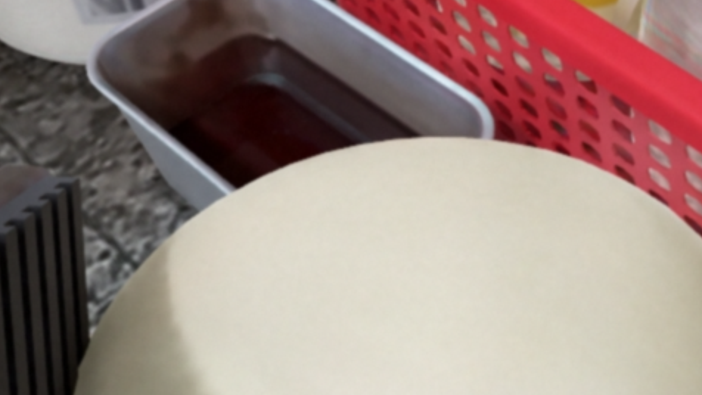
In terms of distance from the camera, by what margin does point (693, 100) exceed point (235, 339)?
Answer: about 22.3 cm
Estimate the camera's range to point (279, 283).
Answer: about 9.2 cm
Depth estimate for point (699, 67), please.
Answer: about 37.0 cm
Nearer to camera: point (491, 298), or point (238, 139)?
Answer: point (491, 298)
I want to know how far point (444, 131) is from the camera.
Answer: about 41.3 cm
